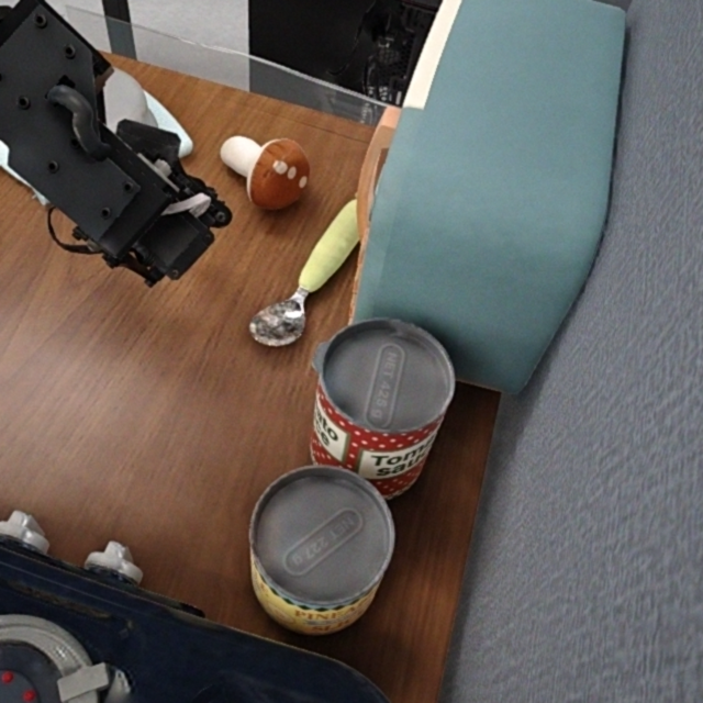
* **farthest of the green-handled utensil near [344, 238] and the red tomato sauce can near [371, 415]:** the green-handled utensil
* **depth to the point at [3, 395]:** 0.416 metres
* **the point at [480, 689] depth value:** 0.304 metres
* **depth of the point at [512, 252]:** 0.336 metres
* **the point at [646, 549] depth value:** 0.176 metres
